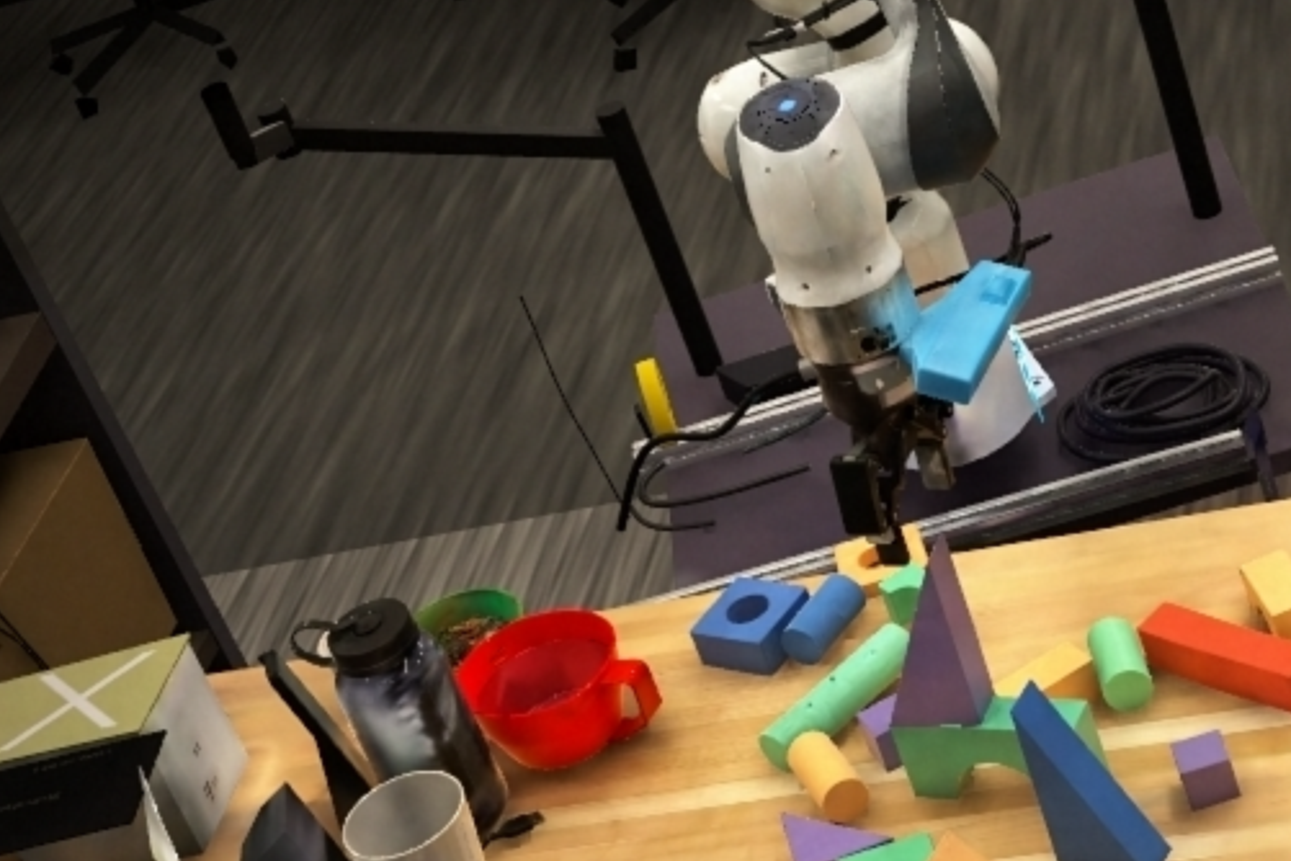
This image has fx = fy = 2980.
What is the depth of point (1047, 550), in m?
2.491
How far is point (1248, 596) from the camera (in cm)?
234.2
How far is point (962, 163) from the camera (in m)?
2.010
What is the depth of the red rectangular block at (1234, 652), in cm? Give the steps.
Real size ≈ 5.0 cm
Edge pixels: (1222, 690), (1242, 627)
Size in the image = √((1242 - 1222)² + (690 - 627)²) = 66 px
Depth = focal length · real size / size in the image = 2980 · 5.0 / 66 = 225.8 cm
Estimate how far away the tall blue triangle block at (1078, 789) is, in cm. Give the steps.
Real size ≈ 5.8 cm
Edge pixels: (1043, 819), (1105, 768)
Size in the image = √((1105 - 1043)² + (819 - 768)²) = 80 px
Depth = focal length · real size / size in the image = 2980 · 5.8 / 80 = 216.1 cm
